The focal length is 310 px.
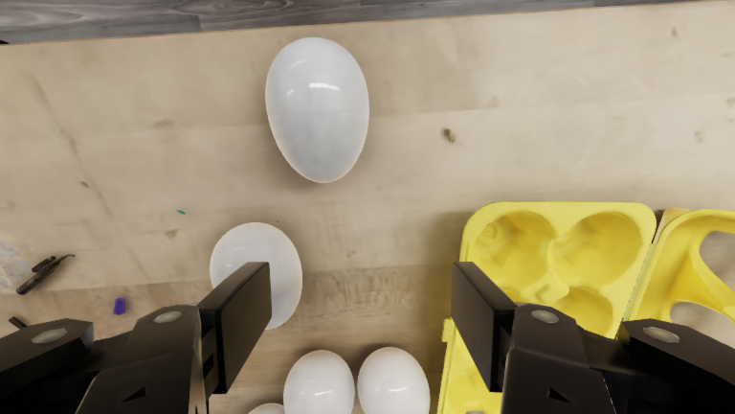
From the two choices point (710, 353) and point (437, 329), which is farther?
point (437, 329)

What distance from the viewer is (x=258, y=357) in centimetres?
21.7

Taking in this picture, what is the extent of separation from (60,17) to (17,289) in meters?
1.210

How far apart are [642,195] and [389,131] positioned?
157 mm

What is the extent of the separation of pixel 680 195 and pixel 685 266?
4.3cm

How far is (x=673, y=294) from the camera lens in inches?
7.54

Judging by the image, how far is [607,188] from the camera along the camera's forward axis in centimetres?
18.1

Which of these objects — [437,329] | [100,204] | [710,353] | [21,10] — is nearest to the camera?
[710,353]

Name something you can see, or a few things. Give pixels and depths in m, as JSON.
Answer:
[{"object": "white egg", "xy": [298, 110], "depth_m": 0.118}]

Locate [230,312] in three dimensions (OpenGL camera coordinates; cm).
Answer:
(-3.4, -2.6, -7.6)

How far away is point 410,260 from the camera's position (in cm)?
19.4

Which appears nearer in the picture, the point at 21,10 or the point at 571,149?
the point at 571,149

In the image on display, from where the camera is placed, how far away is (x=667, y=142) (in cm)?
17.3

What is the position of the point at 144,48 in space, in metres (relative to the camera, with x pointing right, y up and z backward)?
(-0.108, 0.077, -0.149)

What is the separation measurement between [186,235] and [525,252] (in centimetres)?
19.8

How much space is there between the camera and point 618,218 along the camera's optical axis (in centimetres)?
16.3

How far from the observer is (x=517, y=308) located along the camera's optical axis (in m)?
0.068

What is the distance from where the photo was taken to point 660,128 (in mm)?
170
